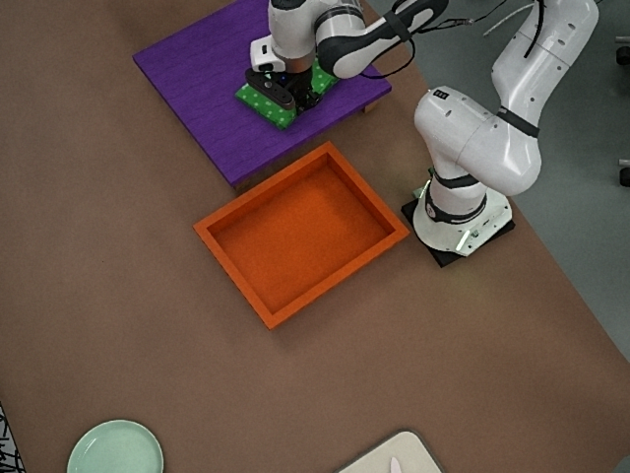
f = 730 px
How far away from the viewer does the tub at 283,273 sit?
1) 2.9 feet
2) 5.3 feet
2
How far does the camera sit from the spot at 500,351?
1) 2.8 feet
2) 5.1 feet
2
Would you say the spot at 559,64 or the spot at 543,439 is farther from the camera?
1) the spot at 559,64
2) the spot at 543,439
2
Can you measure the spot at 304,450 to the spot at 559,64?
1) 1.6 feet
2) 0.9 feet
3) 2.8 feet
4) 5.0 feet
3
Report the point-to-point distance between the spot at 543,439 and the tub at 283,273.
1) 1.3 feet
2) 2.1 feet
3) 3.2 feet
2
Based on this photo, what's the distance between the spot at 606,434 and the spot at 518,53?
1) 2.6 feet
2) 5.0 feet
1
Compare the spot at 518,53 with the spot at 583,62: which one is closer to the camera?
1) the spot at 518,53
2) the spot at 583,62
1
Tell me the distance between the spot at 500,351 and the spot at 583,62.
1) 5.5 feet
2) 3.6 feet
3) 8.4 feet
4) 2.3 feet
1
